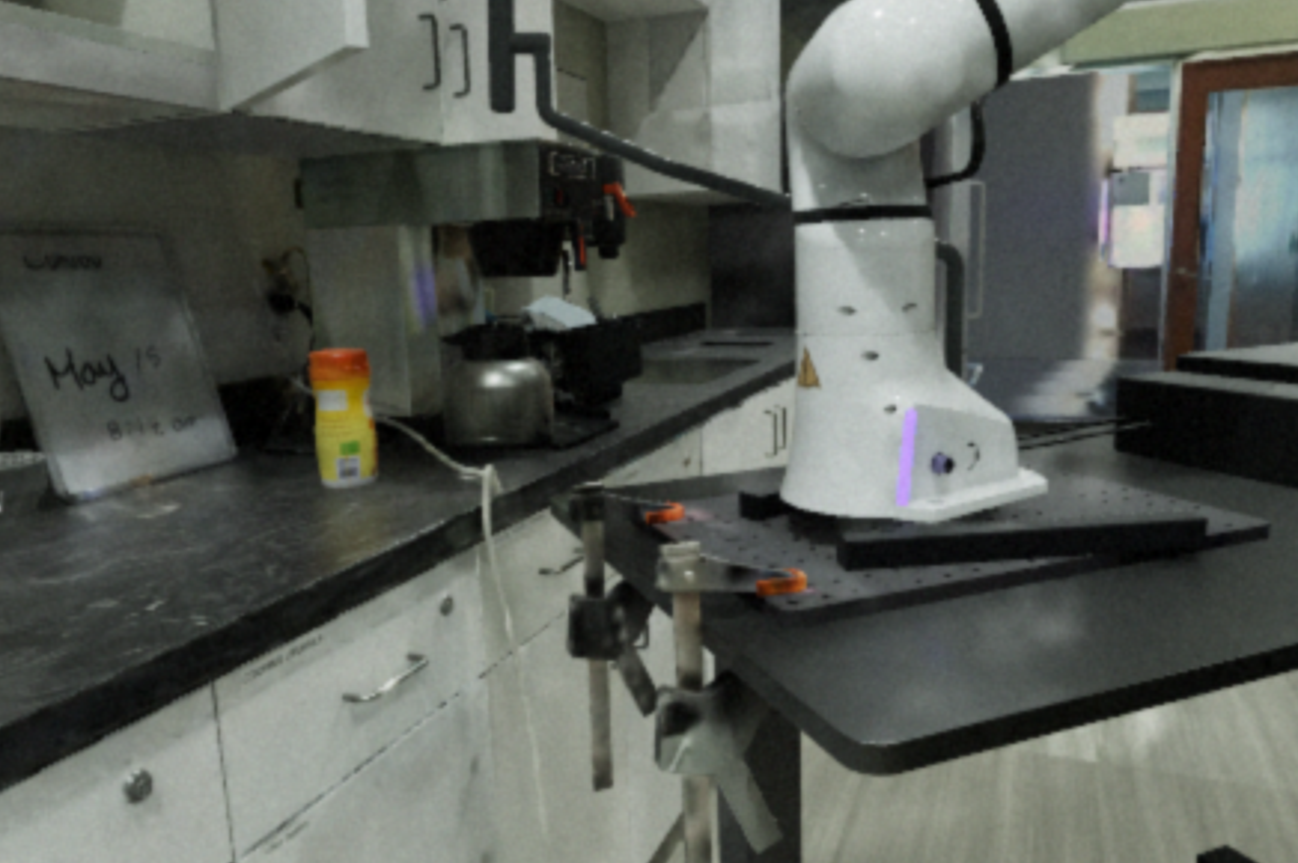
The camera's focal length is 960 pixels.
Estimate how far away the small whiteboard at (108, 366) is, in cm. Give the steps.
Real span ≈ 35.6 cm
Endpoints: (60, 226), (150, 484)
Span in the image = √((150 − 60)² + (484 − 226)²) = 273 px
Depth = focal length × real span ÷ span in the image = 960 × 35.6 ÷ 273 = 125.2 cm
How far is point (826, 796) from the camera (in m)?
1.97
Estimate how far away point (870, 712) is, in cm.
52.2
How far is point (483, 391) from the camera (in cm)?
136.9
